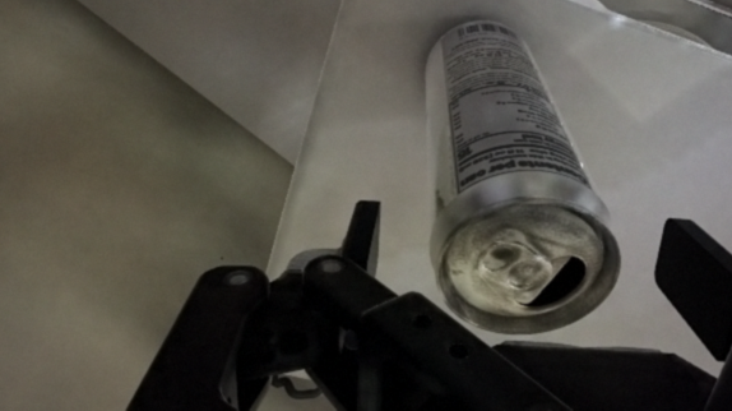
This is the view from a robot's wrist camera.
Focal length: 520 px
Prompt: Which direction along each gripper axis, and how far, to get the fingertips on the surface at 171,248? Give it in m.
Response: left: 0.271 m, down: 0.172 m, forward: 0.291 m

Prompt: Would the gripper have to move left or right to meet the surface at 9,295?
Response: left

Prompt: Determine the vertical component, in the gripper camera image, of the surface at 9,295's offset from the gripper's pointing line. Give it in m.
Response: down: 0.144 m

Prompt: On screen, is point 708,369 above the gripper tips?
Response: no

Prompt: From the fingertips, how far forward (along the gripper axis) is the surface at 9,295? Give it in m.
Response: 0.167 m

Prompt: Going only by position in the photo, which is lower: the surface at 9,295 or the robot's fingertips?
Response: the surface at 9,295

